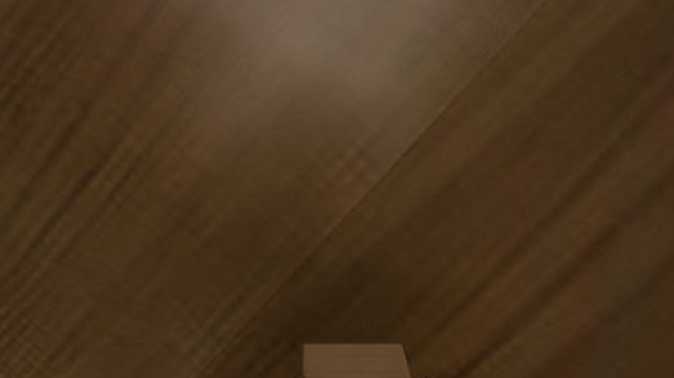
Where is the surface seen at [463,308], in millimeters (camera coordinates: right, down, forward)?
(45, 43, 214)

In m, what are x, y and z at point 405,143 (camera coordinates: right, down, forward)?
(0.022, -0.015, 0.192)

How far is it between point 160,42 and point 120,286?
8.7 centimetres

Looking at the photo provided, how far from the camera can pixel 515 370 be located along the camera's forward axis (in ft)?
0.739

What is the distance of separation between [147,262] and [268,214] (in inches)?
1.82

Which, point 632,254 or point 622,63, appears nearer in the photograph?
point 622,63

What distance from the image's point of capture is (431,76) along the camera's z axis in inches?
7.28

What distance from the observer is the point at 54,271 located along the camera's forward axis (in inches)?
7.82

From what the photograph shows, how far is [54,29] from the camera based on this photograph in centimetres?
17.1

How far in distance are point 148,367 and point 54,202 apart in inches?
2.80

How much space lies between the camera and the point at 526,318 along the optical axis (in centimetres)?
21.8

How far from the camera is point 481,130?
0.630 feet

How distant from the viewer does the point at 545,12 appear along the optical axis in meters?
0.181

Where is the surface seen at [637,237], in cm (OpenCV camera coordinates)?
(10.2, 1.7, 20.9)

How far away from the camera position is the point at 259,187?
19.3 centimetres

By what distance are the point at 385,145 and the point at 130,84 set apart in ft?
0.272

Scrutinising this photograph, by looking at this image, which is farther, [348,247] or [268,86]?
[348,247]

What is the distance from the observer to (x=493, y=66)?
185 millimetres

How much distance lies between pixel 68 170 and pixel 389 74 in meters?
0.108

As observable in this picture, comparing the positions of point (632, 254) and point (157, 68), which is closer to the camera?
point (157, 68)

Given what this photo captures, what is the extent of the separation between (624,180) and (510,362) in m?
0.077
